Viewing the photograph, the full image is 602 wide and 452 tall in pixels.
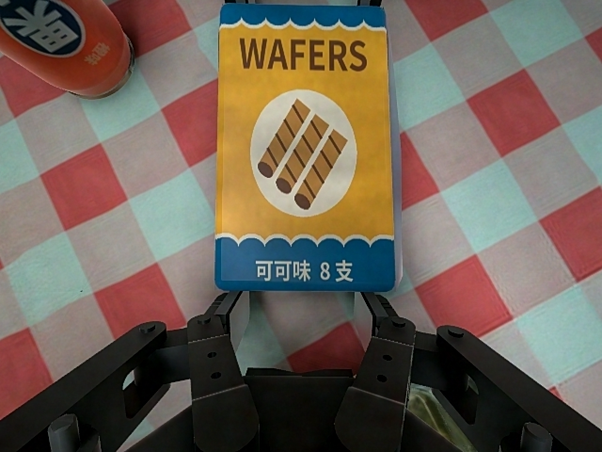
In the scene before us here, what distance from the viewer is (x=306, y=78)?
0.14 metres

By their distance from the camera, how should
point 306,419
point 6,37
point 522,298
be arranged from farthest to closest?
point 522,298 > point 6,37 > point 306,419

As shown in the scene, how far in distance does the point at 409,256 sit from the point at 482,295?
4.5 centimetres

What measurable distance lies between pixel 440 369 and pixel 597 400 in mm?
133

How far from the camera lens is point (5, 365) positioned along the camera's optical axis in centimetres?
15.9

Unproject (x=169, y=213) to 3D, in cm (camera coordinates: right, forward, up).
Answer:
(-7.7, 16.5, 0.7)

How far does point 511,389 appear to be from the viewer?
0.07m

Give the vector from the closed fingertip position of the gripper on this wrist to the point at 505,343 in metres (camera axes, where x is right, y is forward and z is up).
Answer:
(0.113, 0.006, -0.024)

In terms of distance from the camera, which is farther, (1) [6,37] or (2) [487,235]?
(2) [487,235]

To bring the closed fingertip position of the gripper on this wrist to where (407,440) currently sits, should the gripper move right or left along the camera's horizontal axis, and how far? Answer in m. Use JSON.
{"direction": "right", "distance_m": 0.022}

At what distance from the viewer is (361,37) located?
14.0 cm

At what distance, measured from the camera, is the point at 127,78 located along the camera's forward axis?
17.1cm

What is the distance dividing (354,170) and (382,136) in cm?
2.2

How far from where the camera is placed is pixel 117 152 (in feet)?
0.55

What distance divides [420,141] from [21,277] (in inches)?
9.74

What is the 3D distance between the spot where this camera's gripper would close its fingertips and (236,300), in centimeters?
3.8

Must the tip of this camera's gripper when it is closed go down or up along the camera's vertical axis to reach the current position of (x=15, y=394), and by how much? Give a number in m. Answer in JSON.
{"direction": "down", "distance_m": 0.053}

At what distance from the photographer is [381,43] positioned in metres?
0.14

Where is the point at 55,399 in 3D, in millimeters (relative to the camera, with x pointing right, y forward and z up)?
(-60, 68, -43)

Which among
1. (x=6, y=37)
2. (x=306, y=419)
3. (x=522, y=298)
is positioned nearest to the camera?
(x=306, y=419)

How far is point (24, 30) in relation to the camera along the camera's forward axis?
119 mm

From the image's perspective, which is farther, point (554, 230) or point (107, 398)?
point (554, 230)

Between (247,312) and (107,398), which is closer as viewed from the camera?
(107,398)

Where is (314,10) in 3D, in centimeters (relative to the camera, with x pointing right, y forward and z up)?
(0.7, 14.2, 10.9)

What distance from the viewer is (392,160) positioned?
0.14 metres

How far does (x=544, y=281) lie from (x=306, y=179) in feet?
0.48

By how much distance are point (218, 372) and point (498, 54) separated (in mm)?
222
